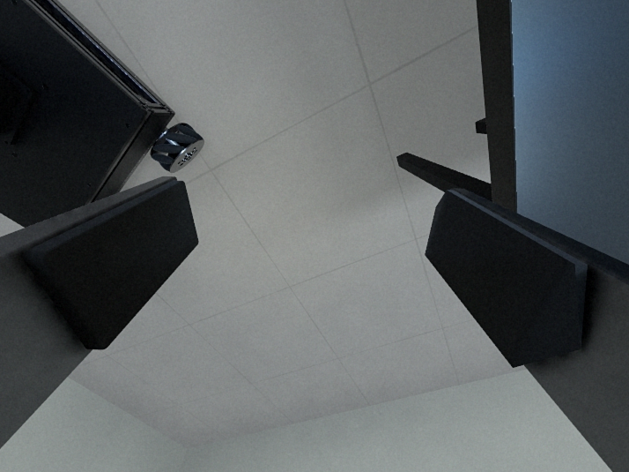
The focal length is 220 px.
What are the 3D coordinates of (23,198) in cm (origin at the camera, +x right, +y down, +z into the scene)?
(-82.5, -10.7, 62.0)

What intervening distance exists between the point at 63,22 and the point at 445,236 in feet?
3.066

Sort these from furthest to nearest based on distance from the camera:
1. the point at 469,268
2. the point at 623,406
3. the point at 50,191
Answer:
the point at 50,191
the point at 469,268
the point at 623,406

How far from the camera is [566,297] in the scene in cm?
3.6

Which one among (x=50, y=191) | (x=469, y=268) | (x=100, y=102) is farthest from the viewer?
(x=50, y=191)

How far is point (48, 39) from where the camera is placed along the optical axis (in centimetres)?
45.5

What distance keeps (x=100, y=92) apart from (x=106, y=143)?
0.115 metres

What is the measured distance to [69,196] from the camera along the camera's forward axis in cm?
61.8

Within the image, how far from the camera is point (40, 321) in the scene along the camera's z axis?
0.035 metres

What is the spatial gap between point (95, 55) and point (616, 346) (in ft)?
2.974

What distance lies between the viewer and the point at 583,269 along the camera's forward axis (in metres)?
0.035

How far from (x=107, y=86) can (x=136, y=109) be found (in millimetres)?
69

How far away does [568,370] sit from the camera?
0.038 metres

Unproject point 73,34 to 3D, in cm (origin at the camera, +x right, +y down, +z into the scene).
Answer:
(-58.0, -48.5, 52.2)

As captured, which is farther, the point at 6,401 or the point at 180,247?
the point at 180,247

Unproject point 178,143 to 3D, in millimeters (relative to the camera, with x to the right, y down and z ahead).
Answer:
(-431, -295, 695)

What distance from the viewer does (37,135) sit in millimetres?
543

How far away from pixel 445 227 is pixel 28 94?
2.847ft

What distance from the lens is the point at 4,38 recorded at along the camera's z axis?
454mm

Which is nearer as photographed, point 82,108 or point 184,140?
point 82,108

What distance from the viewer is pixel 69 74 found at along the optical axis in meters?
0.484

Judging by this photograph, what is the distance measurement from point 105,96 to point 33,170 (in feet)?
1.034

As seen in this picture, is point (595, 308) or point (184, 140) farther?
point (184, 140)
